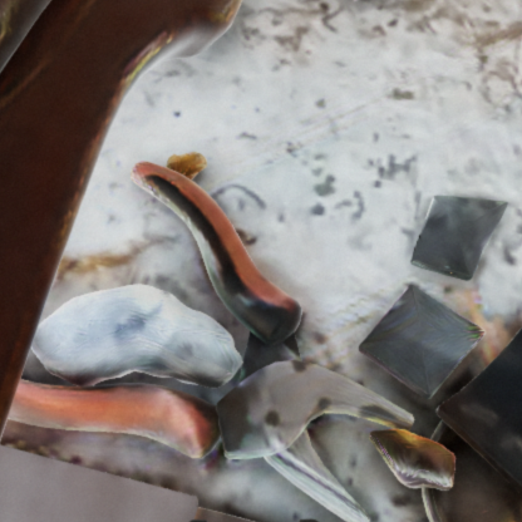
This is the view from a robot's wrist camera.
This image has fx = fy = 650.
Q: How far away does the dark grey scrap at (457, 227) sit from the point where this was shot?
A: 26.2 cm or so.
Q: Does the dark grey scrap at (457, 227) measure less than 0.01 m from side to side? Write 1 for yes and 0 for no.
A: 0
